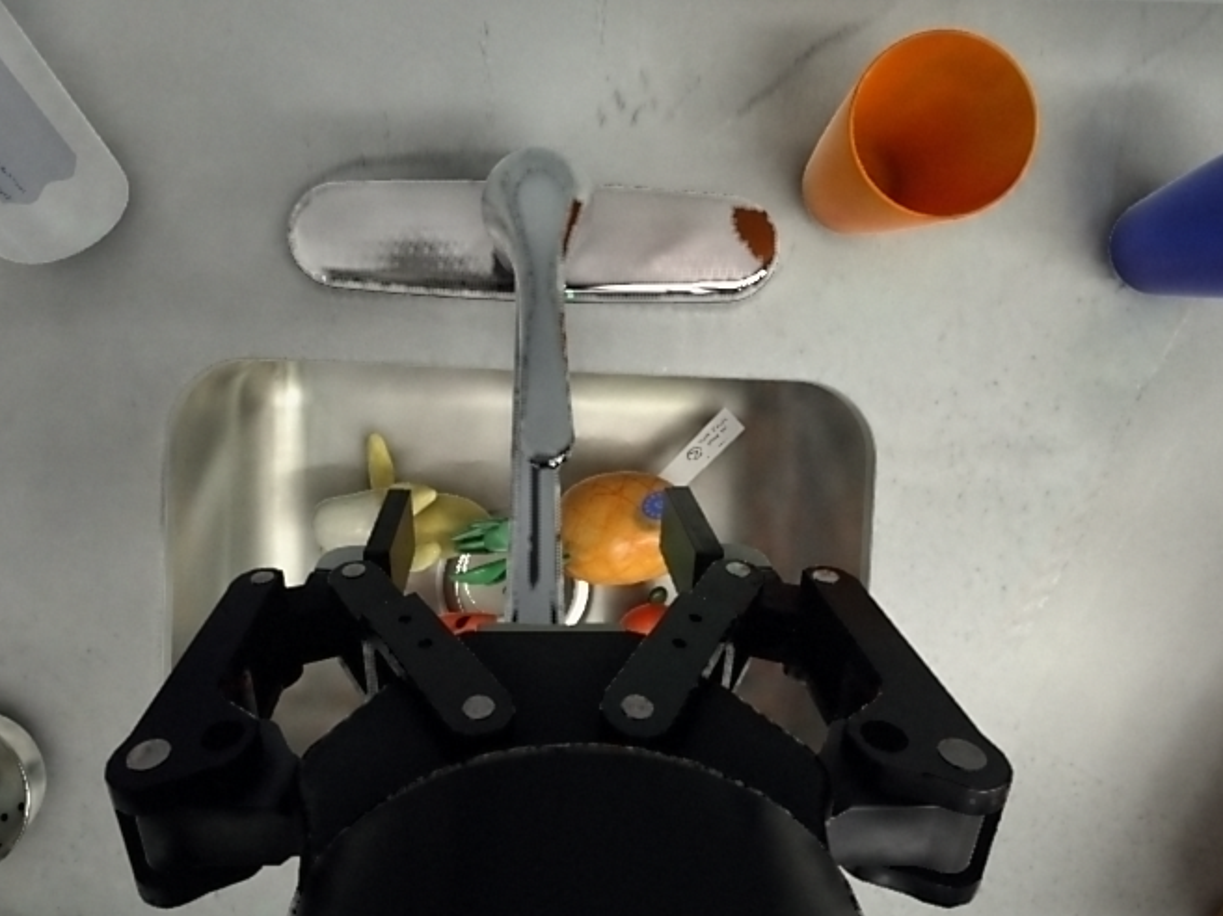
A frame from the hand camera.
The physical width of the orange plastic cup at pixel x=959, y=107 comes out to 77 millimetres.
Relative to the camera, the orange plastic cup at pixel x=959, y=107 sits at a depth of 309 millimetres.
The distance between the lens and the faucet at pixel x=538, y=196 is 244 millimetres.
